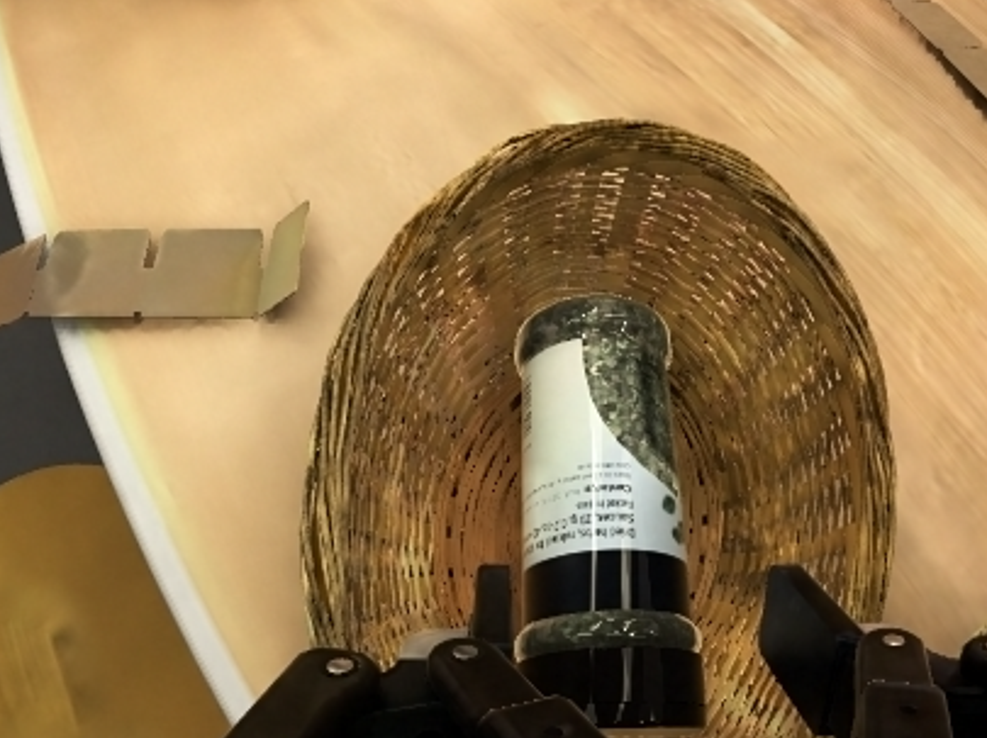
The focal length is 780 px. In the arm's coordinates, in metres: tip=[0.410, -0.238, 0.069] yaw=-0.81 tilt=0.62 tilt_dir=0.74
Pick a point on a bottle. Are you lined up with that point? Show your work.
Bottle: pixel (593, 381)
Spot straight below the gripper: (622, 612)
Error right in the image ~ -0.004 m
Error up in the image ~ 0.065 m
Image right, in the arm's axes = (cos(yaw), sin(yaw)) = (cos(-0.81), sin(-0.81)) = (0.689, -0.724)
Image up, in the arm's axes = (-sin(yaw), cos(yaw)) = (0.724, 0.689)
Move = error right * image right + error up * image up = -0.004 * (0.689, -0.724) + 0.065 * (0.724, 0.689) = (0.044, 0.048) m
Goal = tip + move = (0.410, -0.238) + (0.044, 0.048) = (0.454, -0.190) m
Length of the move = sqrt(0.044**2 + 0.048**2) = 0.065 m
Lined up (within 0.02 m)? 0.065 >= 0.02, so no
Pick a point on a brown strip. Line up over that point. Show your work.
Brown strip: pixel (215, 286)
Spot straight below the gripper: (622, 612)
Error right in the image ~ -0.139 m
Error up in the image ~ 0.125 m
Image right, in the arm's axes = (cos(yaw), sin(yaw)) = (cos(-0.81), sin(-0.81)) = (0.689, -0.724)
Image up, in the arm's axes = (-sin(yaw), cos(yaw)) = (0.724, 0.689)
Move = error right * image right + error up * image up = -0.139 * (0.689, -0.724) + 0.125 * (0.724, 0.689) = (-0.005, 0.187) m
Goal = tip + move = (0.410, -0.238) + (-0.005, 0.187) = (0.405, -0.051) m
Length of the move = sqrt((-0.005)**2 + 0.187**2) = 0.187 m
Already lined up (within 0.02 m)? 0.187 >= 0.02, so no
